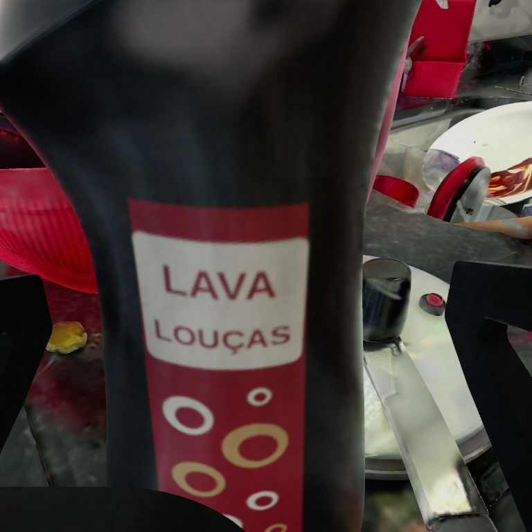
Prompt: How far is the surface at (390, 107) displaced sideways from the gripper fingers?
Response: 94 millimetres right

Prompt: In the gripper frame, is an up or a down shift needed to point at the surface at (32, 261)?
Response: down

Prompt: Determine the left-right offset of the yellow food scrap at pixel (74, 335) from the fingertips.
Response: 109 millimetres left

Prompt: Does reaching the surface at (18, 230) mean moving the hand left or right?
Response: left

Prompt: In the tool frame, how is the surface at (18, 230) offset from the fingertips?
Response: 124 millimetres left, then 34 millimetres down, then 132 millimetres forward

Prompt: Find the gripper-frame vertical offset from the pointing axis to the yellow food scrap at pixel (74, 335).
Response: 102 millimetres down

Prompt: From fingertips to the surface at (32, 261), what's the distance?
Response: 200 millimetres

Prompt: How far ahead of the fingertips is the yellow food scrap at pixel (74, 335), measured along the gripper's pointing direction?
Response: 136 millimetres

